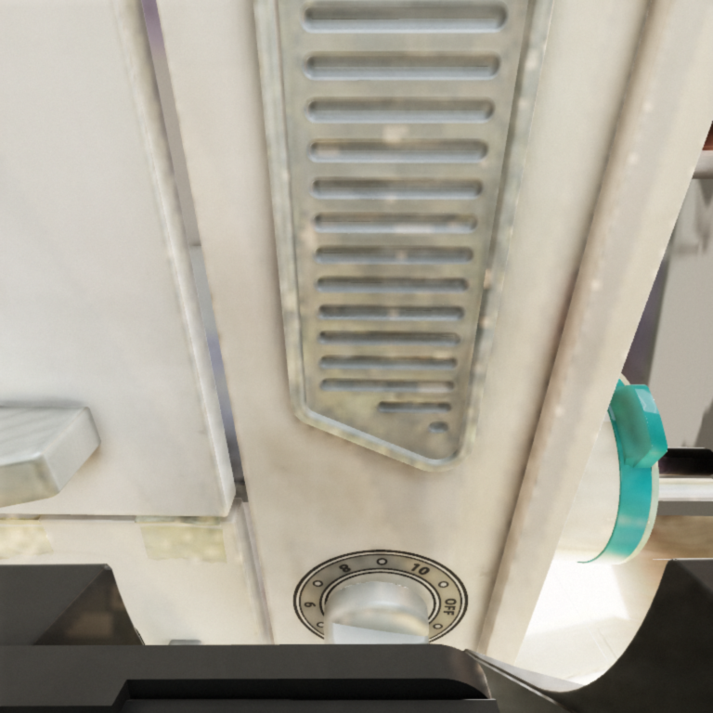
Operator: Please report the distance between the lens and point (669, 51). I need it in cm. Reply in plain English.
Robot: The estimated depth of point (669, 51) from the camera is 6.1 centimetres.
Operator: Looking at this photo, is point (151, 451) or point (523, 695) farther from where the picture was taken? Reply in plain English.
Robot: From the camera's viewpoint, the farther of point (151, 451) and point (523, 695) is point (151, 451).
Operator: does the camera sit more than 5.3 centimetres from point (13, 293)
Robot: Yes.
Operator: Estimate, in the real 3D scene, the distance from point (166, 16) to point (523, 695). I need it in cm. Reply in plain English.
Robot: Point (166, 16) and point (523, 695) sit about 13.9 centimetres from each other.
Operator: From the camera, how far is point (579, 190)? I need it in cm. Reply in plain English.
Robot: From the viewpoint of this photo, point (579, 190) is 7.6 centimetres away.
